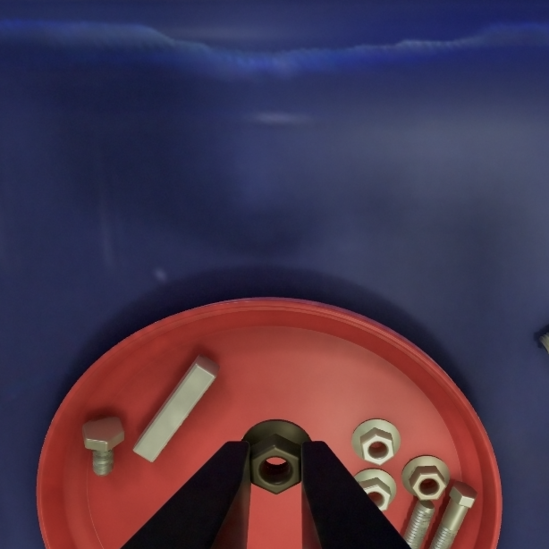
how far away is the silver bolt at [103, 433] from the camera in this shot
About 6.1 inches
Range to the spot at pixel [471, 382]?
About 6.1 inches
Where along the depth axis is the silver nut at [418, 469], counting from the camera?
About 6.1 inches
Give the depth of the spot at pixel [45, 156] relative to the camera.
About 5.7 inches
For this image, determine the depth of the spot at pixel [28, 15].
About 5.5 inches
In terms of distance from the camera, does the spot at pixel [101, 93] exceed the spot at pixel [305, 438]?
Yes
